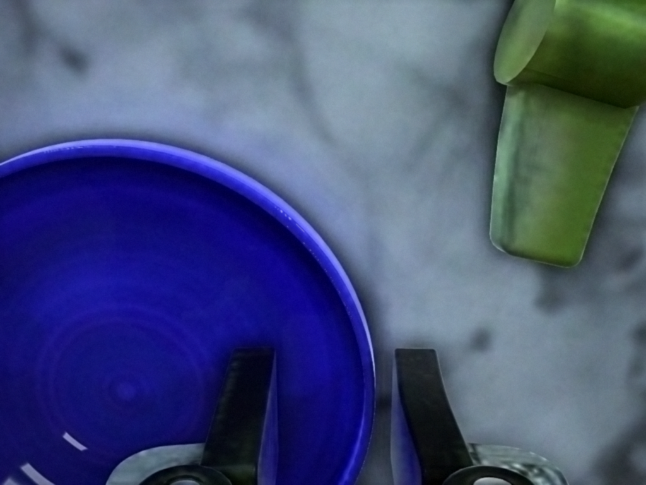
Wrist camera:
1. does pixel [32, 446] sit closer to the lens than pixel [549, 140] does
no
2. How far is it from pixel [511, 241] over to pixel [549, 140]?
1.5 centimeters
3. How far is pixel [368, 222] away from pixel [269, 33]?
3.5 centimeters
4. If you stretched a string from pixel [303, 203] straight to pixel [32, 446], how long would it be?
6.7 centimeters
